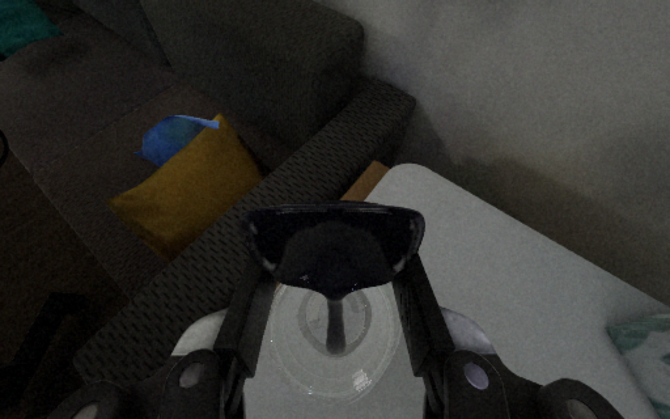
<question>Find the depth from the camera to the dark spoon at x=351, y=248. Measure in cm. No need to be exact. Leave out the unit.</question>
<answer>10</answer>
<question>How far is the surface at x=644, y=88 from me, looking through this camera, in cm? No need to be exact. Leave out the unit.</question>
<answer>28</answer>
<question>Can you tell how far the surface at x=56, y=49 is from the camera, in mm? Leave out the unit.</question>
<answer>861</answer>
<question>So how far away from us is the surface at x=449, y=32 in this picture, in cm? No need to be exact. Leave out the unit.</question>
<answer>37</answer>
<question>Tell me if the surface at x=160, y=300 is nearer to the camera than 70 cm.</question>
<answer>yes</answer>
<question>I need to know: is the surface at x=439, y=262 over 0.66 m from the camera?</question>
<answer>no</answer>
